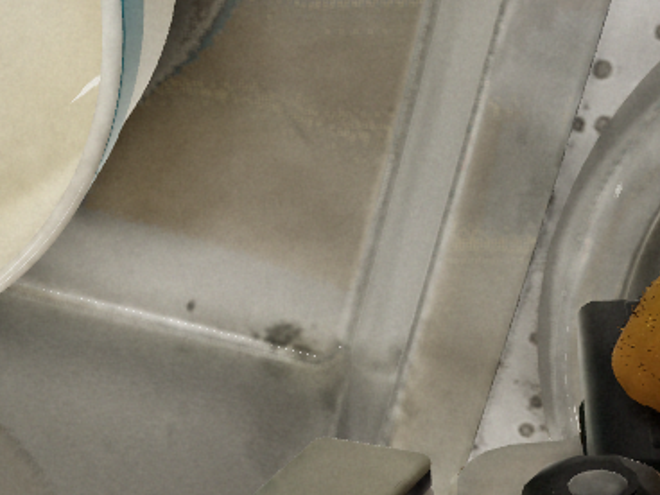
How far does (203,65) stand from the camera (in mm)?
323

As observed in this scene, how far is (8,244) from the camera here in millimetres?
292

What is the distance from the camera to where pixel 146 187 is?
33.4 cm

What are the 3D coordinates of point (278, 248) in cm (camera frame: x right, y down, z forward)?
(-1.0, 0.0, 33.5)

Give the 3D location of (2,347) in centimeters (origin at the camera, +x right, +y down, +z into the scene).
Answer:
(-6.3, 2.0, 33.1)

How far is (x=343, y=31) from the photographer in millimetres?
316

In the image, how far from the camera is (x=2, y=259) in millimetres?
284

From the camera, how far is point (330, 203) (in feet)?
1.082

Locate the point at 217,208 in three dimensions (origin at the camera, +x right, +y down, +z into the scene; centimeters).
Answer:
(-2.2, -0.8, 33.4)

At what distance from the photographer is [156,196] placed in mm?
335

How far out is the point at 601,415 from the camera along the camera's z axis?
13.9 cm

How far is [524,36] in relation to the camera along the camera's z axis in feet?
0.791
